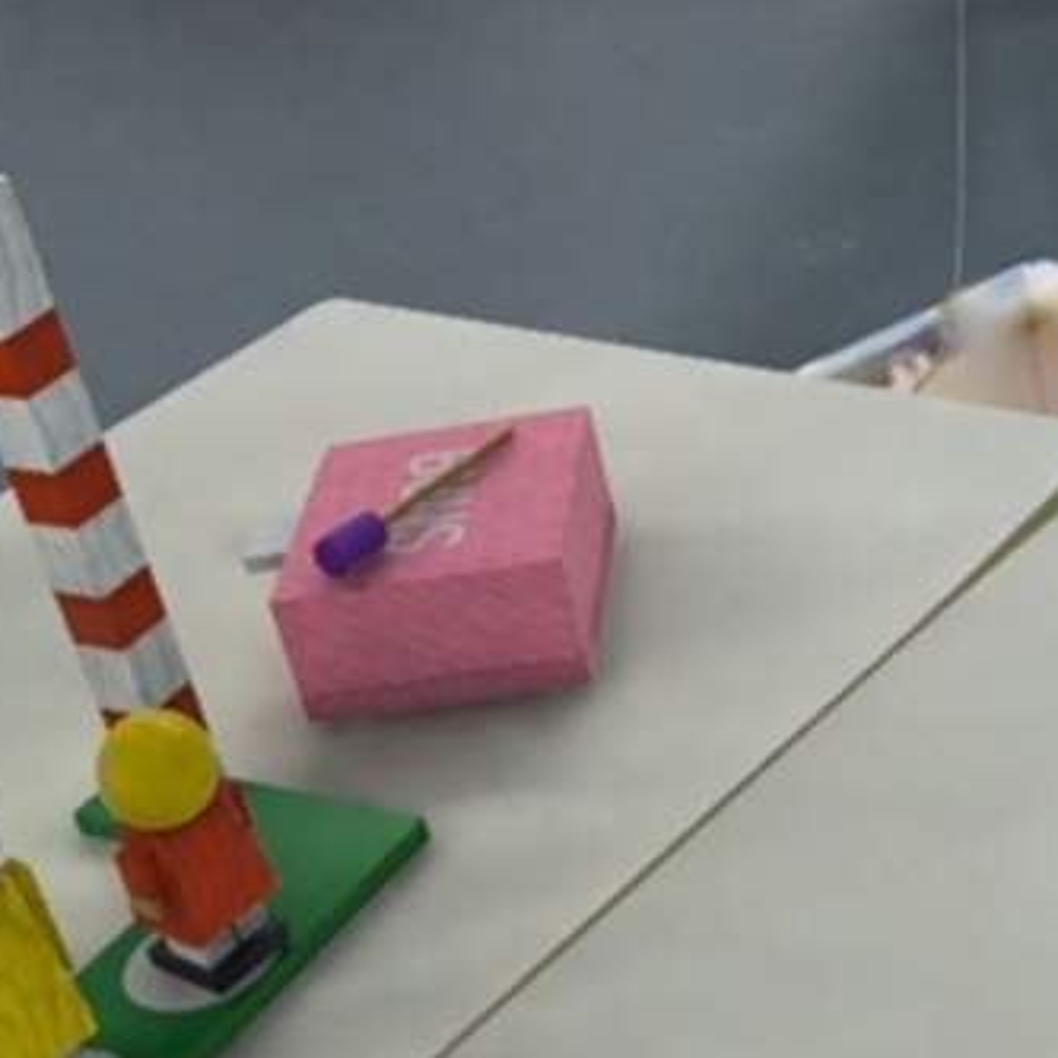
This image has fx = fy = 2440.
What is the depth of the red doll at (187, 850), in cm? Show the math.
Actual size ~ 4.0 cm
Opposite edges: (120, 875), (256, 826)
Size in the image = sqrt((256 - 120)**2 + (875 - 826)**2) = 145 px
Depth = focal length * actual size / size in the image = 2440 * 4.0 / 145 = 67.3 cm
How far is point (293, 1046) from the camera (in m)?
0.638
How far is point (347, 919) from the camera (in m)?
0.677
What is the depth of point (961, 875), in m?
0.644
